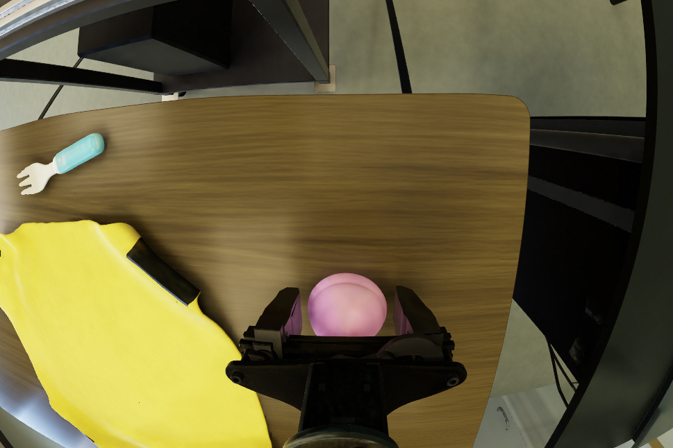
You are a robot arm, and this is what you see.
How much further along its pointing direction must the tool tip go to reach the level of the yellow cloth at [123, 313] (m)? 0.006 m
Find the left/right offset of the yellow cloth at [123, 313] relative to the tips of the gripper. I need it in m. Left: 0.168 m
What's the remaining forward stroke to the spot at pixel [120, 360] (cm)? 0.6 cm
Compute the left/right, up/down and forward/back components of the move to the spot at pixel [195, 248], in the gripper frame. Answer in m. Left: 0.095 m, up: 0.029 m, forward: 0.008 m
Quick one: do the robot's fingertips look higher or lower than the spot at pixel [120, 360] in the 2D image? Higher
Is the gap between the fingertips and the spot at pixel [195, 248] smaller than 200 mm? Yep
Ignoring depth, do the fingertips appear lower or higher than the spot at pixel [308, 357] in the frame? Higher
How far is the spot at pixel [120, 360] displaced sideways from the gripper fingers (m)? Left: 0.192 m
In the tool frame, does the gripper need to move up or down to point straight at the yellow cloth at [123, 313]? Down
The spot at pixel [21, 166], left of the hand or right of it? Left
